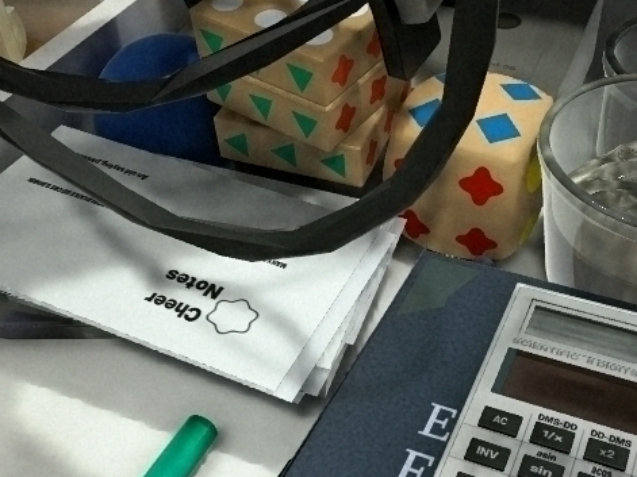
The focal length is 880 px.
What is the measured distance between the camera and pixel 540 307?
24.6 centimetres

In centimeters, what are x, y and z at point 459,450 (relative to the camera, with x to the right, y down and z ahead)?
(3.4, 5.1, 21.1)

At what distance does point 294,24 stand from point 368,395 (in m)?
0.127

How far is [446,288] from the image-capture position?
0.888 feet

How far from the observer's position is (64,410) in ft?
0.922

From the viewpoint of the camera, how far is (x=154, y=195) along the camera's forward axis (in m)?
0.301

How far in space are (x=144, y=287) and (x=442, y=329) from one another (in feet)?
0.296

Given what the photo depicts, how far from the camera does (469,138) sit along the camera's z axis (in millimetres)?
288

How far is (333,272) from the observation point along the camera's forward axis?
0.274 metres

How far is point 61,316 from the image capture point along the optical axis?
301mm

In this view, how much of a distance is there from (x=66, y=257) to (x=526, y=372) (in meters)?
0.144

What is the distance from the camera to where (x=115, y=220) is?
0.291 m

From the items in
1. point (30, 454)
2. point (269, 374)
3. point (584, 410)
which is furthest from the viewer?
point (30, 454)

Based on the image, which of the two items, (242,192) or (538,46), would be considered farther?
(538,46)

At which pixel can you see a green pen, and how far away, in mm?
(185, 453), 254 mm

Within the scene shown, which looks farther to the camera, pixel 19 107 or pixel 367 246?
pixel 19 107

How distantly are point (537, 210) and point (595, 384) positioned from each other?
10.0 centimetres

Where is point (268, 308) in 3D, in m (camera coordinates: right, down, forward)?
(-0.015, 0.021, 0.262)
